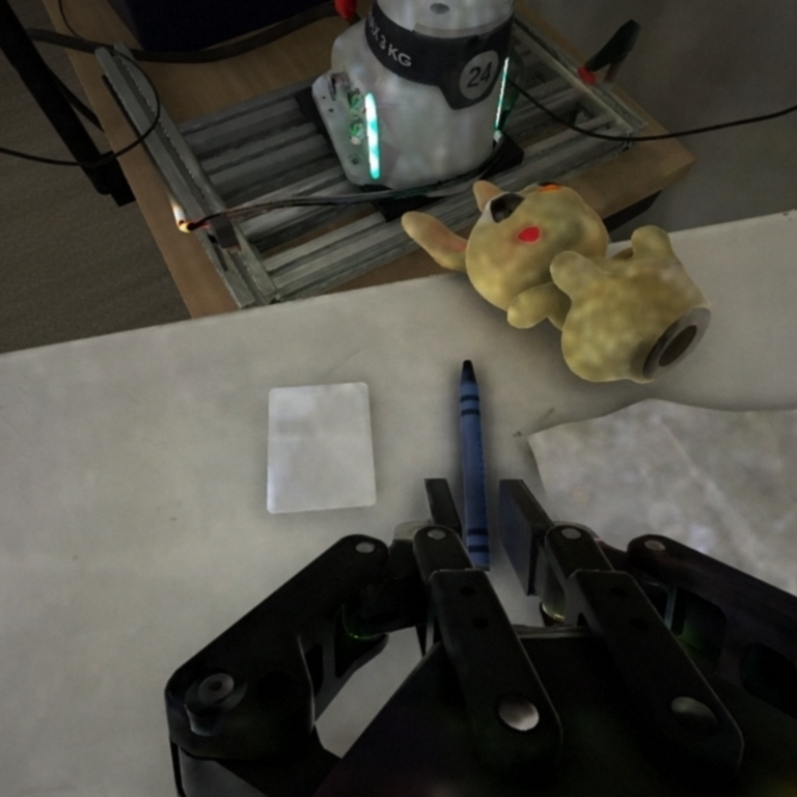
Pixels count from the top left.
[request] State the up/down offset of point [250, 392] from the gripper's pointing line in the gripper frame.
[reply] 3.1 cm up
[request] can u tell if the yellow toy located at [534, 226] is left or right of gripper
[reply] right
[request] Tell me the along-axis distance from the gripper's tips to the yellow toy.
[reply] approx. 3.6 cm
